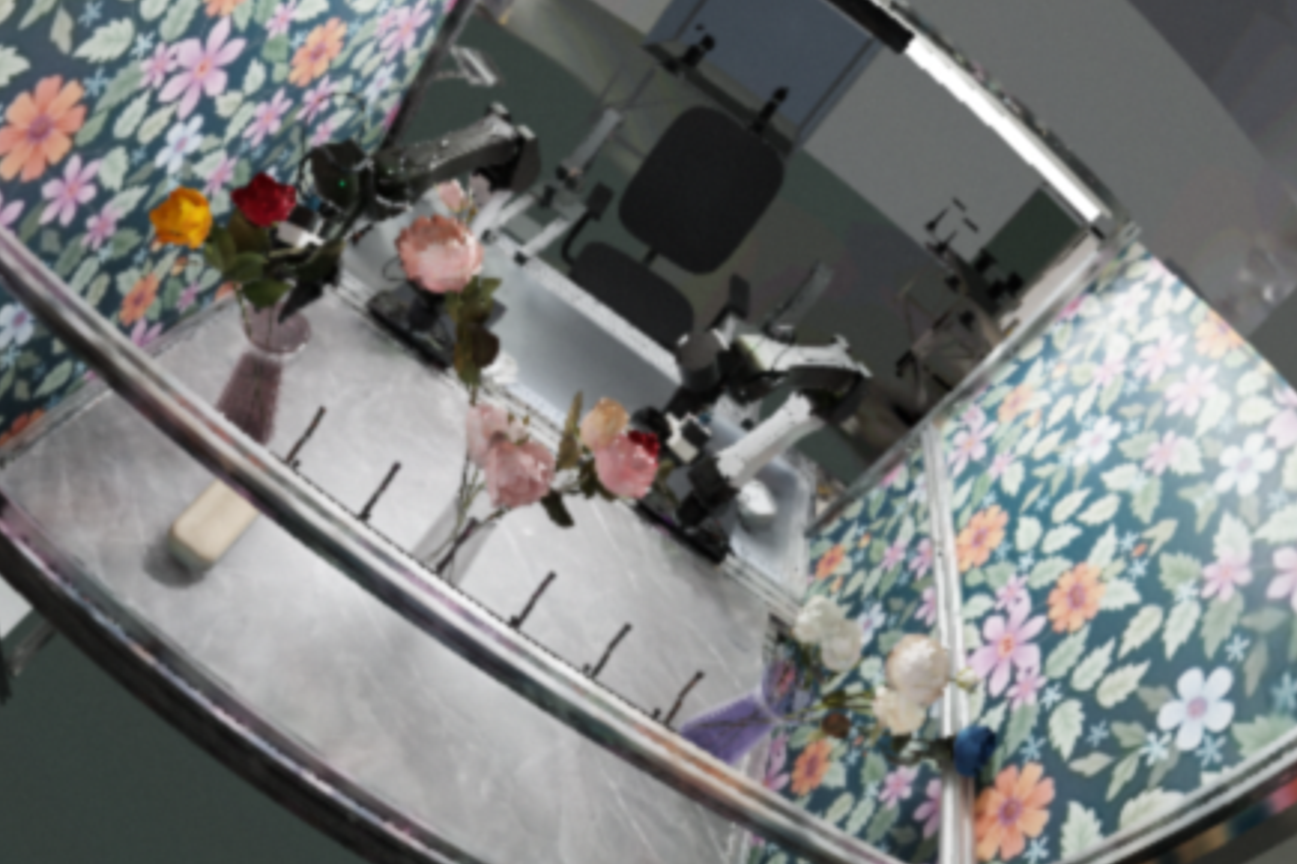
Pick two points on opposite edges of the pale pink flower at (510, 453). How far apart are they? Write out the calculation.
Real size ≈ 9.6 cm
Edge pixels: (508, 507), (512, 412)
Apparent size = √((512 − 508)² + (507 − 412)²) = 95 px
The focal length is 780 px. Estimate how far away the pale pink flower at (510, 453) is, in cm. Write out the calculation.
Depth = focal length × real size / apparent size = 780 × 9.6 / 95 = 78.8 cm
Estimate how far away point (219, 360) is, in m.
1.108
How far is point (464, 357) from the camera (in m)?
0.817
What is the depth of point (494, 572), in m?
1.154
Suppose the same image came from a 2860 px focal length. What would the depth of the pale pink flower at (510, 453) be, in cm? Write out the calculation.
Depth = focal length × real size / apparent size = 2860 × 9.6 / 95 = 289.0 cm
